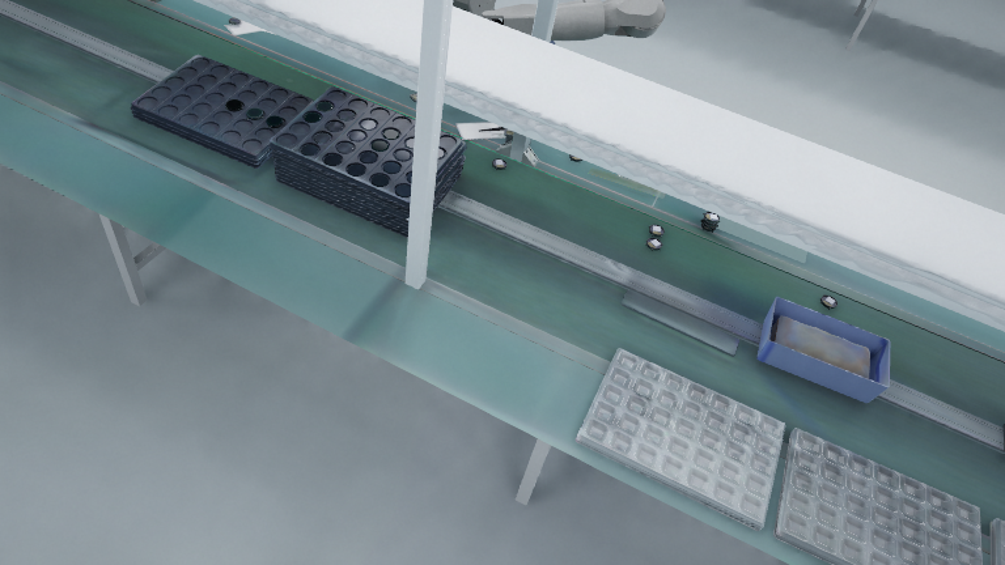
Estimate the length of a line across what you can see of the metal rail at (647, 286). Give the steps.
Real size ≈ 89.2 cm
Edge pixels: (443, 199), (761, 335)
Size in pixels = √((761 − 443)² + (335 − 199)²) = 346 px
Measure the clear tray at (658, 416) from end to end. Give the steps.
Real size ≈ 40.1 cm
Edge pixels: (595, 395), (774, 478)
Size in pixels = √((774 − 595)² + (478 − 395)²) = 197 px
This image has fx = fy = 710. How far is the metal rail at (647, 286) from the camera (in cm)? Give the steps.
Distance from the camera = focal length × real size / size in pixels = 710 × 89.2 / 346 = 183.0 cm
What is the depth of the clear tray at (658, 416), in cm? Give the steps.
Distance from the camera = focal length × real size / size in pixels = 710 × 40.1 / 197 = 144.5 cm
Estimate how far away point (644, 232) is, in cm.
196.2
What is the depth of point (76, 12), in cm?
227.5
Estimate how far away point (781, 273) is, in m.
1.930
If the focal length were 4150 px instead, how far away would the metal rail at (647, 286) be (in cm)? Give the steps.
Distance from the camera = focal length × real size / size in pixels = 4150 × 89.2 / 346 = 1069.9 cm
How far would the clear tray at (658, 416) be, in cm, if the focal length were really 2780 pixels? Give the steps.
Distance from the camera = focal length × real size / size in pixels = 2780 × 40.1 / 197 = 565.9 cm
